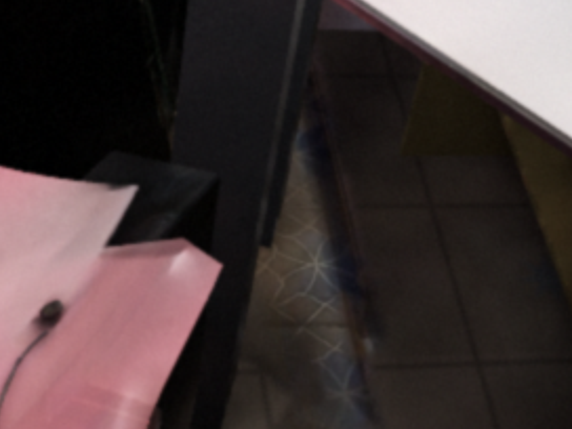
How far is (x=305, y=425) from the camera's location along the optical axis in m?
2.47

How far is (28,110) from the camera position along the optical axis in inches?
88.42

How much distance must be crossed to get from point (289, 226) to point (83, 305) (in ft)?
4.31

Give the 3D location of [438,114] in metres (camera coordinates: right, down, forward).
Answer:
(0.330, -0.216, 2.936)

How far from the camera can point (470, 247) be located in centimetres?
284.2

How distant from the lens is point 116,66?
2.47 meters

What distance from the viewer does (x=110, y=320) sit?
1507 millimetres

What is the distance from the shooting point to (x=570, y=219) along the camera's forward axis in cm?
247.4

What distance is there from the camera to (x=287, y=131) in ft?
8.31

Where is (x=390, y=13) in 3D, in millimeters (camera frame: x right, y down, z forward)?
(107, -206, 1392)

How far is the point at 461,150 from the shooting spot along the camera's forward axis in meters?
3.03

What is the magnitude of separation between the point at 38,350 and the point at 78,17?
955mm

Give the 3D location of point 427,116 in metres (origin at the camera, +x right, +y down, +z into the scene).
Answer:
(0.307, -0.212, 2.937)

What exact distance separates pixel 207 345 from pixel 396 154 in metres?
0.91

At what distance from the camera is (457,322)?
2.69 metres
